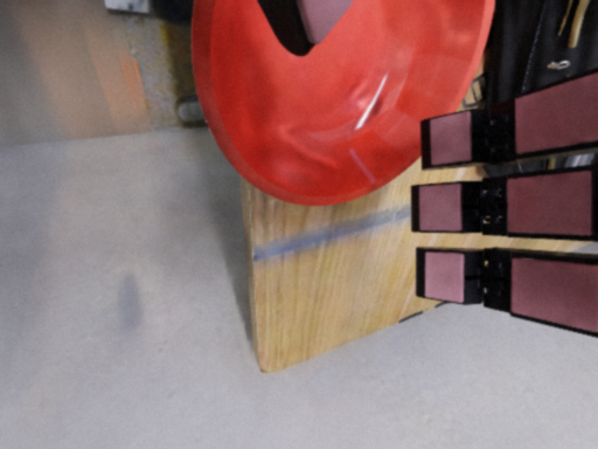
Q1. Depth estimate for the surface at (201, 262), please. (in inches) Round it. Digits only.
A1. 22

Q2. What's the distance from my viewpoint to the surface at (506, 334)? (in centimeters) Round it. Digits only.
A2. 49

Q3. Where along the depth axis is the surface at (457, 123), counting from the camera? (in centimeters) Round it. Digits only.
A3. 15

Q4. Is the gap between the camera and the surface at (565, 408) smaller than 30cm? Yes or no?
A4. no

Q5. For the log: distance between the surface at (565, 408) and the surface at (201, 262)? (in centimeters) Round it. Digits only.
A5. 57

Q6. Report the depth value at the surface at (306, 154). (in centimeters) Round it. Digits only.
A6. 21

